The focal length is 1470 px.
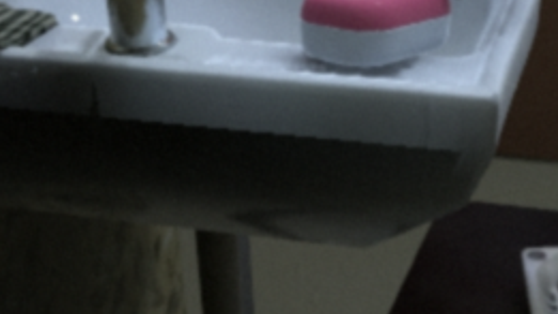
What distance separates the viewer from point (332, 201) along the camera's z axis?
3.643ft

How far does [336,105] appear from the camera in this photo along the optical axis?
103.5 centimetres

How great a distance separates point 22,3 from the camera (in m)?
1.37

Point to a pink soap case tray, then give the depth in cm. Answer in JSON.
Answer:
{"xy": [326, 5], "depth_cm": 106.0}

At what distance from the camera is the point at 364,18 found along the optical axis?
3.425ft

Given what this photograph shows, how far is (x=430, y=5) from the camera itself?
1.09 meters

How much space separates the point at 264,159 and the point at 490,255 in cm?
37.4

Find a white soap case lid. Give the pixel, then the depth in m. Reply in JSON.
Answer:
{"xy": [422, 33], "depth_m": 1.083}

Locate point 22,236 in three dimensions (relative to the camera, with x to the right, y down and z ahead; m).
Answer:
(-0.284, 0.088, 1.628)

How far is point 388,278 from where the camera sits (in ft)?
7.54

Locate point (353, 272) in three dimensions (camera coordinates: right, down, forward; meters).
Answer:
(0.118, 0.183, 2.320)

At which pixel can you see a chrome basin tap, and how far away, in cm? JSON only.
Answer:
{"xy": [140, 13], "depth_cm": 108.4}

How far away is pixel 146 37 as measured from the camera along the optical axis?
1094 mm

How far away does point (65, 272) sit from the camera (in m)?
1.74
